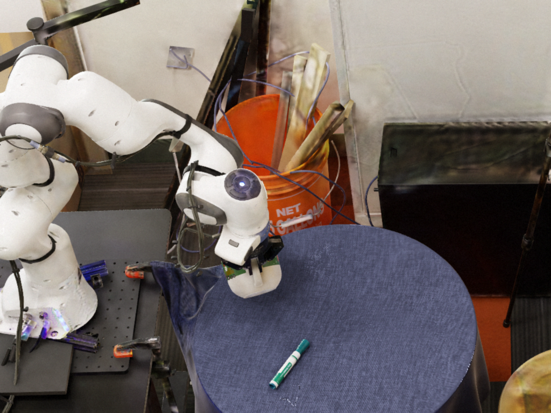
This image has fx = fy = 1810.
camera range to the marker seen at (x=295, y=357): 3.79 m
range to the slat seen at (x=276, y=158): 4.94 m
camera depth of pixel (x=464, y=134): 4.55 m
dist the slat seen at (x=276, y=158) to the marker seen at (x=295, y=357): 1.23 m
